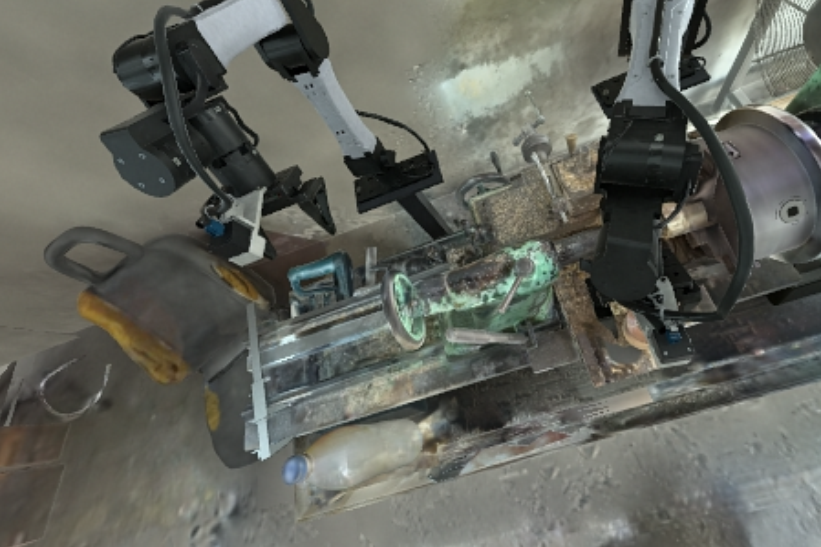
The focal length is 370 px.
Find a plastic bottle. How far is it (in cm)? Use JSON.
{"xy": [377, 450], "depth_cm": 62.0}
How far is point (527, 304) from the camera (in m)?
0.527
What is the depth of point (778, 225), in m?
0.413
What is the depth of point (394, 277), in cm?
53.0
